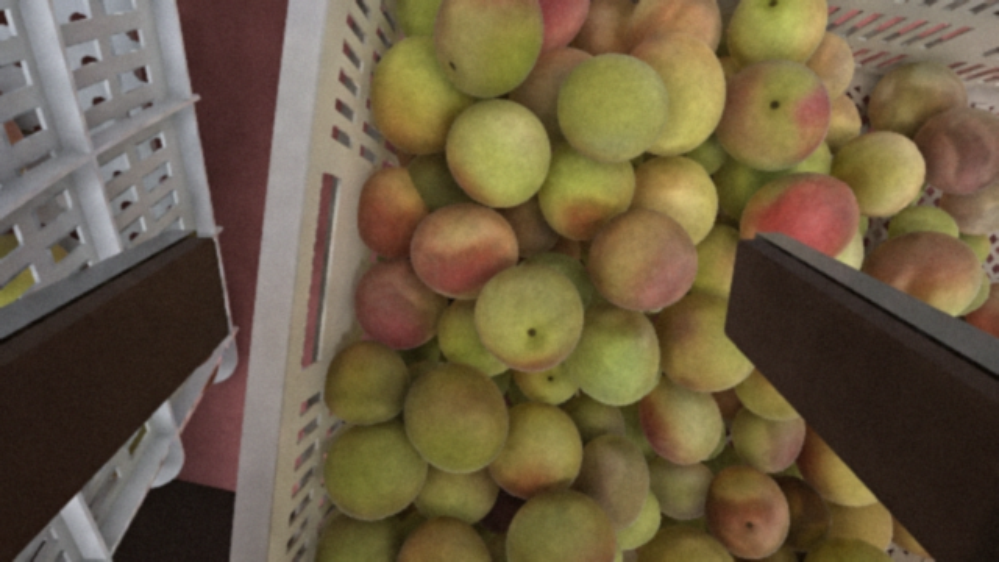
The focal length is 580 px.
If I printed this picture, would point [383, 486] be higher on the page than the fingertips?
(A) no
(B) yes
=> A
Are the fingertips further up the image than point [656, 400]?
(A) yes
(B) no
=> A
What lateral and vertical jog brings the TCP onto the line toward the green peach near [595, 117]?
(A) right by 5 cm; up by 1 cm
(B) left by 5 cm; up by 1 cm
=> A
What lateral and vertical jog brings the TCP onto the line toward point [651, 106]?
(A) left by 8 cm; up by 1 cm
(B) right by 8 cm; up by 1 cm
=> B
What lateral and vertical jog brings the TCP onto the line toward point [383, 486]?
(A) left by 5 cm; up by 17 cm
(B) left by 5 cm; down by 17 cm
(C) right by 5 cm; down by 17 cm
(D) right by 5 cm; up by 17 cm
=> B
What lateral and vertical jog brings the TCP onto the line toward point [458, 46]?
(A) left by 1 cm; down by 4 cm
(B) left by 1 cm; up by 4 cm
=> B
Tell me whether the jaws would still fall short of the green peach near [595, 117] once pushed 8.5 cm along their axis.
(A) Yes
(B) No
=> A
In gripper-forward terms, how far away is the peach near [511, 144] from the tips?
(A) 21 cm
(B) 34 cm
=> A
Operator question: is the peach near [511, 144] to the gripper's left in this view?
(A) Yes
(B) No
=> B
